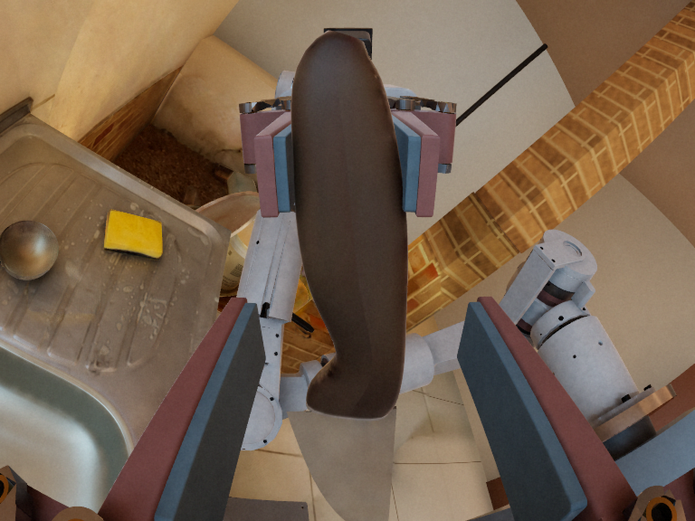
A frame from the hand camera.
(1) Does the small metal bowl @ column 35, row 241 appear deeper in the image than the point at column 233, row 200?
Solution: No
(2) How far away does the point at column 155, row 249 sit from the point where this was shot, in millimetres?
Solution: 493
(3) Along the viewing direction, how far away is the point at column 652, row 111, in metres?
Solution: 0.680
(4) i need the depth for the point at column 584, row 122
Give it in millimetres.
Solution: 821
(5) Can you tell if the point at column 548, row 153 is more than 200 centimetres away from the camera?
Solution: No
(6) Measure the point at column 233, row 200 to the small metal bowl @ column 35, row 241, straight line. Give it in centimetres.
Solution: 79.0
